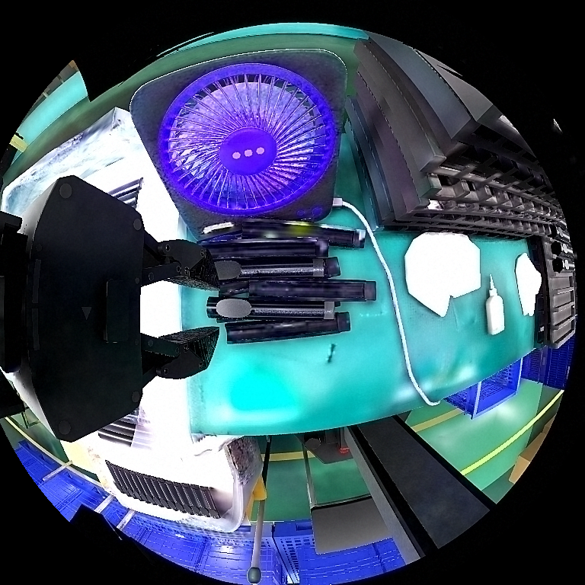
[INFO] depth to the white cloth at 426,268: 227 mm
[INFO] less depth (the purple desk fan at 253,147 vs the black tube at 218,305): the purple desk fan
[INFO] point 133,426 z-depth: 206 mm
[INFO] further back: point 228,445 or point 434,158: point 228,445
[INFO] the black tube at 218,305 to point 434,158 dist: 218 mm
